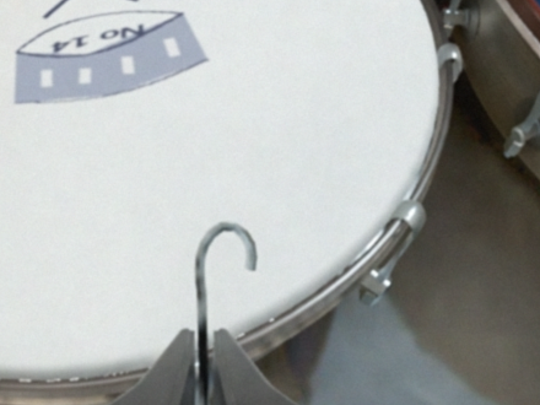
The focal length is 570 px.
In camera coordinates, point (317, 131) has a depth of 0.233 m.
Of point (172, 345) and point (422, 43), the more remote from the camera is point (422, 43).
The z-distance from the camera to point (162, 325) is 0.183 m.
